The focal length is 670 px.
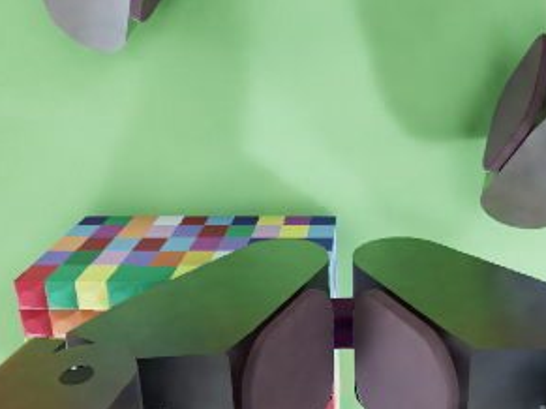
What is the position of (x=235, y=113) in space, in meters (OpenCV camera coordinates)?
(-0.011, -0.027, 0.200)

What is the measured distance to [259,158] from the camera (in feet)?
0.668

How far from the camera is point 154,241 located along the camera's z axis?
7.69 inches

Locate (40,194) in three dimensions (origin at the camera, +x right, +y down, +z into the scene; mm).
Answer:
(-73, -3, 217)

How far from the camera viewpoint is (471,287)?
12.2 centimetres

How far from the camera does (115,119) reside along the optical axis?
0.205 metres

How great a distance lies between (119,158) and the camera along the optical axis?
0.688ft

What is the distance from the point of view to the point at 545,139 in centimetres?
14.2

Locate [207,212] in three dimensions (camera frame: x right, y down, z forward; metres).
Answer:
(-0.020, 0.003, 0.212)

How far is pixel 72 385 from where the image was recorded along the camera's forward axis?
0.099m

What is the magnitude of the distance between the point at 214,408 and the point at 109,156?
11.7cm

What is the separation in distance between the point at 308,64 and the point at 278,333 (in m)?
0.099

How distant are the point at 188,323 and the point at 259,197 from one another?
0.311 feet

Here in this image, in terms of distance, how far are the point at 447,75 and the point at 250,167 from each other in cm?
6.5

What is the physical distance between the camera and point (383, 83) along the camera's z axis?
0.625ft

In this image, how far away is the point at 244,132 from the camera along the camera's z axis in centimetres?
20.1
